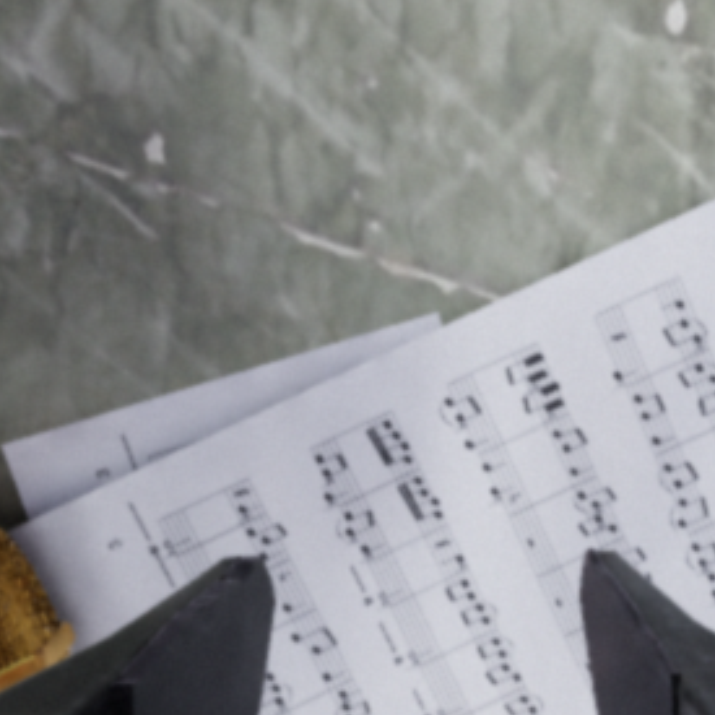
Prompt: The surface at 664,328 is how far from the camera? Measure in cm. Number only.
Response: 24.5

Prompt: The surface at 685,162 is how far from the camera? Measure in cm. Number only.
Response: 24.4

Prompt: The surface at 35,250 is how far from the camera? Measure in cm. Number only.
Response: 26.6

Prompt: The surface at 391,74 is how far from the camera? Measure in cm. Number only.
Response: 25.2

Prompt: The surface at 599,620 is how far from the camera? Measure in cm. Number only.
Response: 12.5

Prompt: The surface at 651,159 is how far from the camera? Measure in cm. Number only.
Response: 24.5

